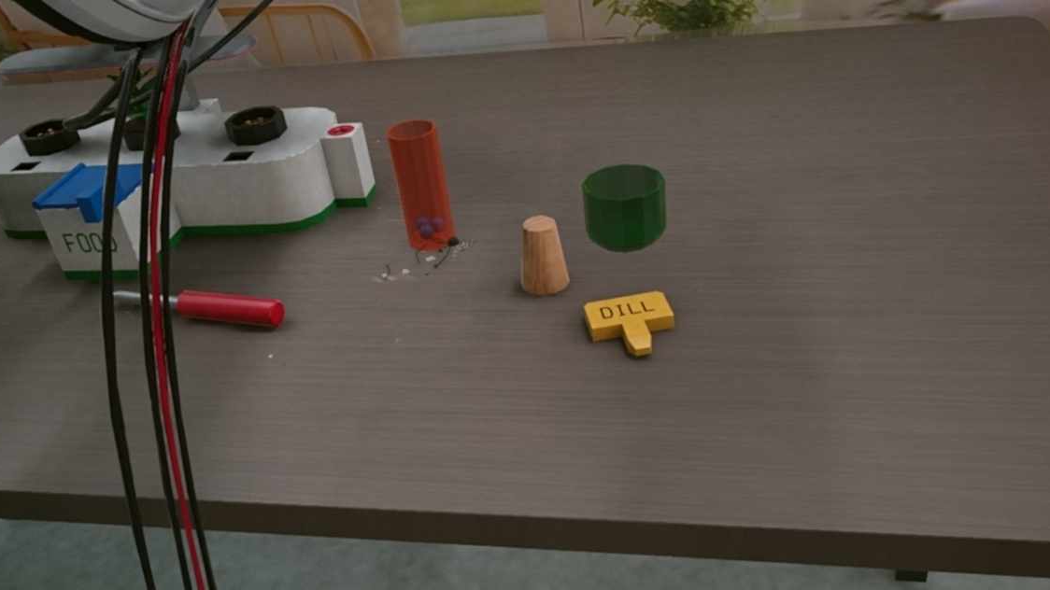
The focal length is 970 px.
| the vial major axis length | 9.8 cm |
| the vial - width | 3.6 cm |
| breadth of the dome | 5.8 cm |
